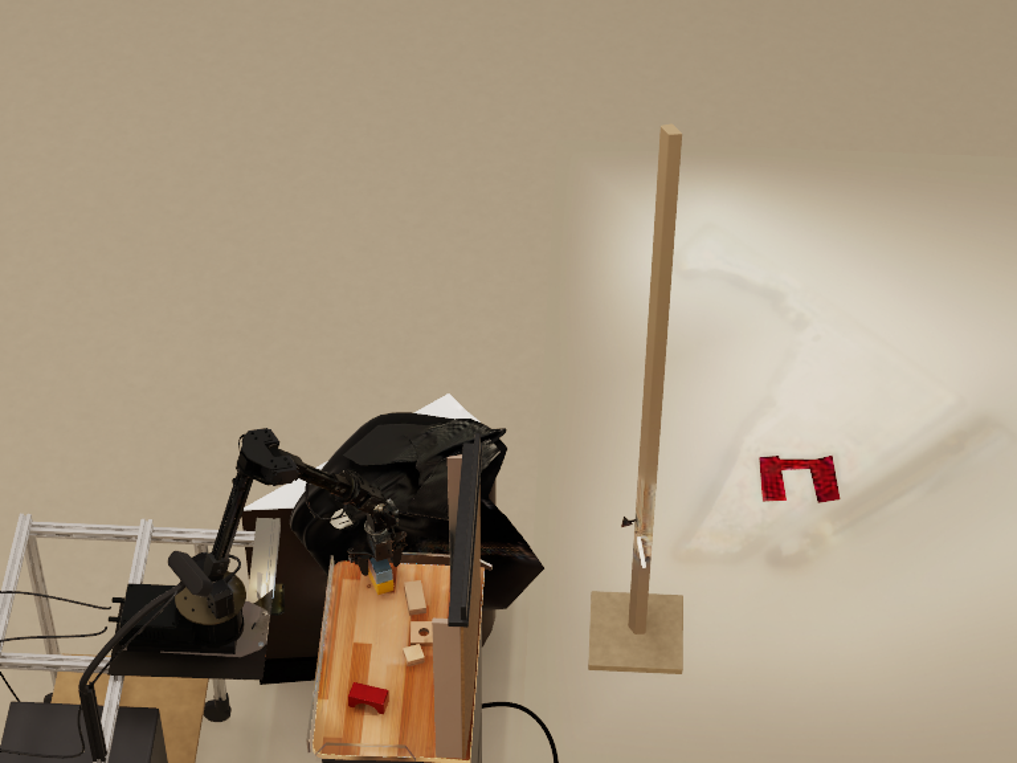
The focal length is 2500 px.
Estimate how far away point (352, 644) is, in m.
4.152
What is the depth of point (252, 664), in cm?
407.0
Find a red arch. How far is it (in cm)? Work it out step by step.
Position in the image: (375, 698)
Opposite edges: (349, 693), (387, 702)
Span in the image = sqrt((387 - 349)^2 + (702 - 693)^2) = 39 px
True span ≈ 6.4 cm
Distance = focal length * true span / span in the image = 2500 * 6.4 / 39 = 410.3 cm
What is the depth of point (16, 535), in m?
4.266
